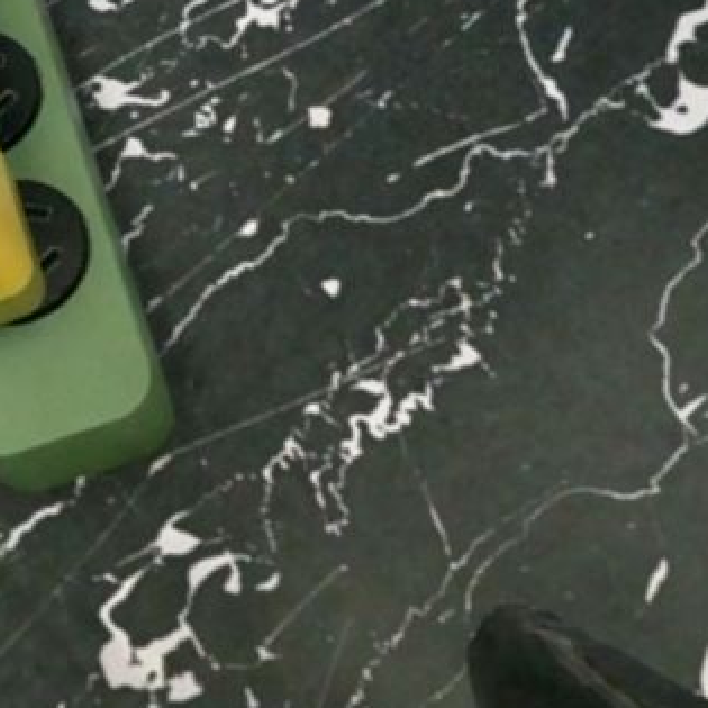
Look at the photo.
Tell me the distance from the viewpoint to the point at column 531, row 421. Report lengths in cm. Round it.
29 centimetres

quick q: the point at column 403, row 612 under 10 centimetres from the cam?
No

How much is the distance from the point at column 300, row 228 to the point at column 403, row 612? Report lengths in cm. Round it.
10 centimetres

